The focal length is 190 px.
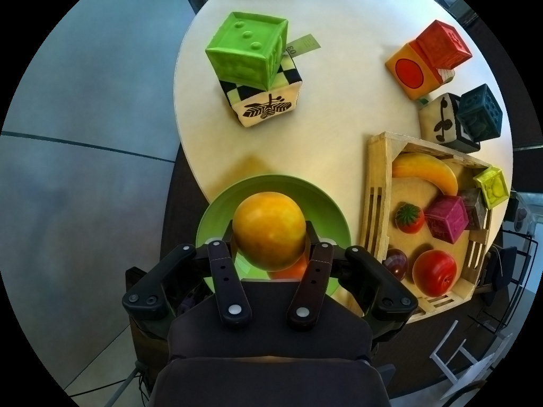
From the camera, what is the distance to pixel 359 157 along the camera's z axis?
247 mm

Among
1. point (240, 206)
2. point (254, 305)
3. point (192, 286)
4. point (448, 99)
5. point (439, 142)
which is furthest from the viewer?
point (439, 142)

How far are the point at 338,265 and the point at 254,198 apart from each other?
0.237ft

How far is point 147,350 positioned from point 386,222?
619 mm

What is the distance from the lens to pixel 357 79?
0.235 meters

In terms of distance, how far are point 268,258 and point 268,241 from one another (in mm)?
14

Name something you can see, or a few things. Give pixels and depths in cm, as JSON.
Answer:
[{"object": "checkered cube", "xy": [254, 105], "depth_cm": 18.3}, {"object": "picture cube", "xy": [423, 82], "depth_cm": 17.9}, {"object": "green block", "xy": [261, 47], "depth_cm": 11.4}, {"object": "red apple", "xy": [433, 272], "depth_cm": 19.4}, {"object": "strawberry", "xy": [408, 223], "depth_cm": 21.3}, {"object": "fruit", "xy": [259, 229], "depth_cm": 12.0}]

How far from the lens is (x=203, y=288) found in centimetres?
33.8

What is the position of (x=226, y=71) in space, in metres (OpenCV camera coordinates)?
(-0.042, -0.125, 0.149)

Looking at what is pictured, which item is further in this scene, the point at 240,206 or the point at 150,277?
the point at 240,206

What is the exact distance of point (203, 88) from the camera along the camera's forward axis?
241 mm

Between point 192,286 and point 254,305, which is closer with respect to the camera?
point 254,305

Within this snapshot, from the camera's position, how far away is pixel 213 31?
0.754ft

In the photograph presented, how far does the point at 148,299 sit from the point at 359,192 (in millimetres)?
264

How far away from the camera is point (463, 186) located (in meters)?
0.240

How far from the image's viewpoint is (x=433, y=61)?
0.471ft

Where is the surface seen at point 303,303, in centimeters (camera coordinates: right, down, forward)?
(1.2, 3.9, 6.7)

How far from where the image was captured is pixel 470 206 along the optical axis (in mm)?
190
